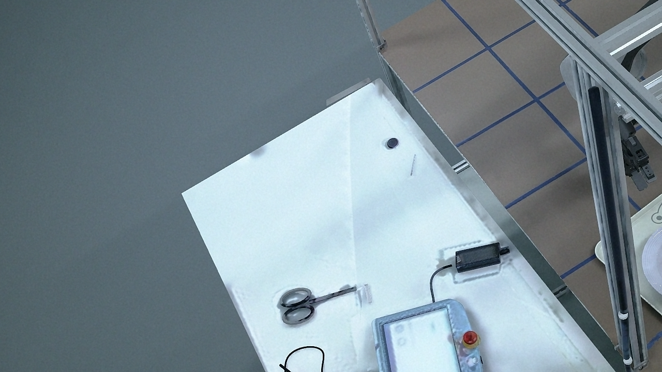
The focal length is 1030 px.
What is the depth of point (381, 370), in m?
2.35
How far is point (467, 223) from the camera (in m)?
2.57
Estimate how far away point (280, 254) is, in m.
2.68
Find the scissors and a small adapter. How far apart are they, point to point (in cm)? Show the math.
Scissors: at (301, 303), depth ≈ 256.2 cm
Small adapter: at (479, 256), depth ≈ 247.1 cm
Difference in the image plane ≈ 44.7 cm
Depth difference = 256.2 - 247.1 = 9.1 cm
Total distance = √(difference in the image plane² + depth difference²) = √(44.7² + 9.1²) = 45.6 cm
